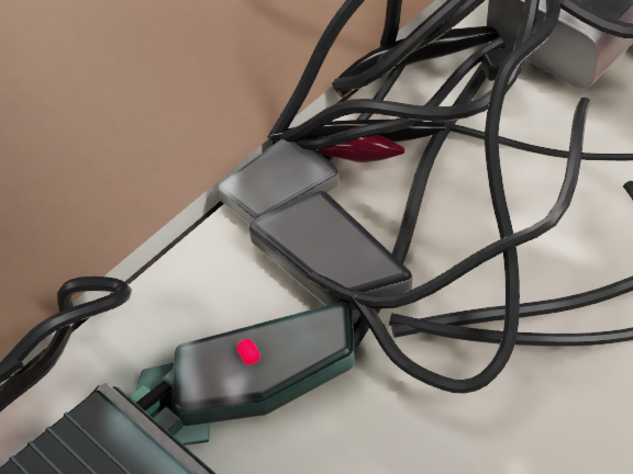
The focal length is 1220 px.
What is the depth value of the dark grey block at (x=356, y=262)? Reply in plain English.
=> The dark grey block at (x=356, y=262) sits about 46.8 cm away.
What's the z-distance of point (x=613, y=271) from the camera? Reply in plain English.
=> 47.8 cm, roughly.
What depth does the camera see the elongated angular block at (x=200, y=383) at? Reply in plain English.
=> I'd say 44.0 cm.
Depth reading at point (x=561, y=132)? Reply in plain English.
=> It's about 52.0 cm away.
